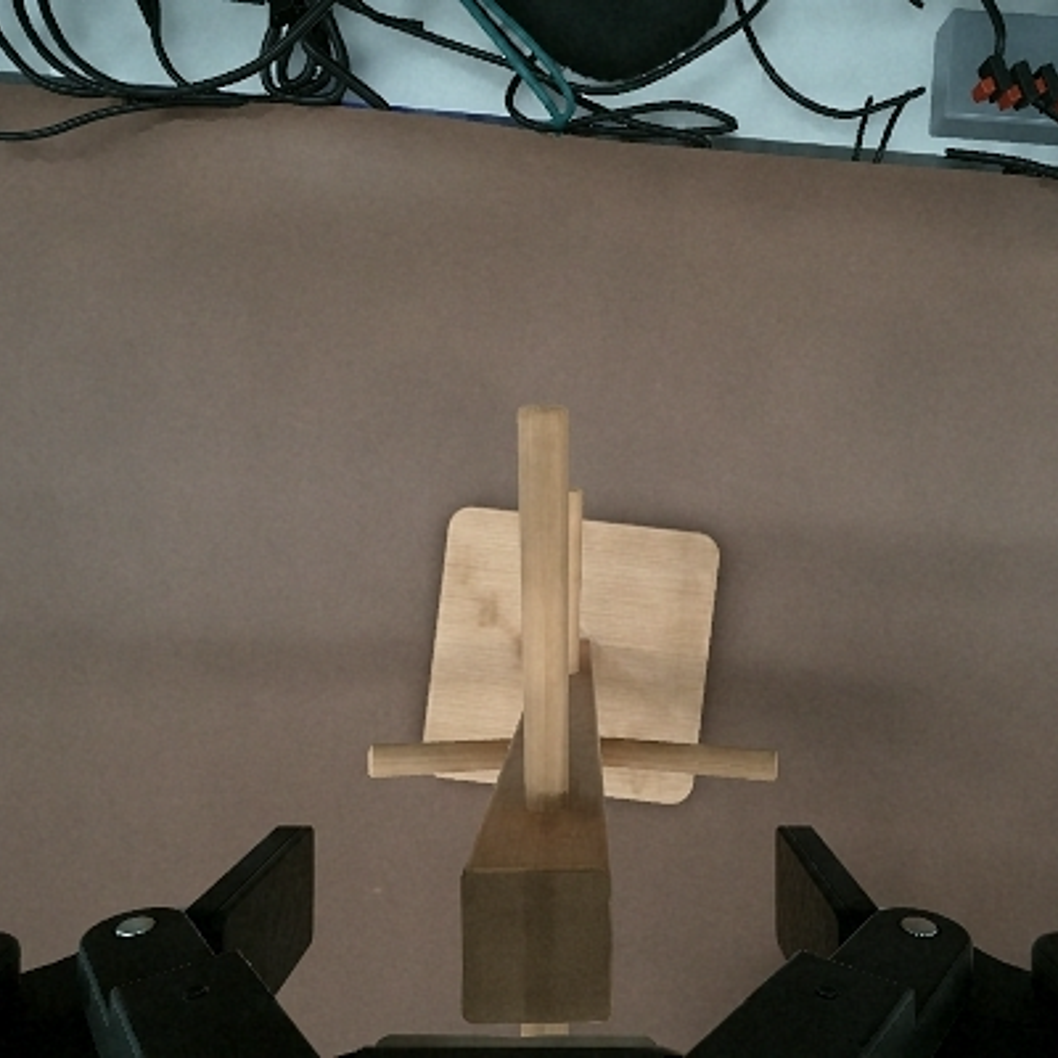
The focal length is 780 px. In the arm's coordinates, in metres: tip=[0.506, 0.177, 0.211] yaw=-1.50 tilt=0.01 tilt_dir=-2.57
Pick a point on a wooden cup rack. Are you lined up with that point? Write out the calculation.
Wooden cup rack: at (609, 654)
Spot straight below the gripper: (565, 688)
Error right in the picture ≈ 0.024 m
Error up in the picture ≈ -0.005 m (measured in the arm's xy plane; from this camera angle, the point appears above the landing spot)
Picture right, in the arm's axes = (cos(yaw), sin(yaw)) = (cos(-1.50), sin(-1.50)) = (0.071, -0.997)
Picture up, in the arm's axes = (-sin(yaw), cos(yaw)) = (0.997, 0.071)
Move = error right × picture right + error up × picture up = 0.024 × (0.071, -0.997) + (-0.005) × (0.997, 0.071) = (-0.003, -0.024) m
New position = tip + move = (0.506, 0.177) + (-0.003, -0.024) = (0.503, 0.153) m
Distance to move = √((-0.003)² + (-0.024)²) = 0.024 m
Lined up (within 0.02 m)? 0.024 ≥ 0.02, so no
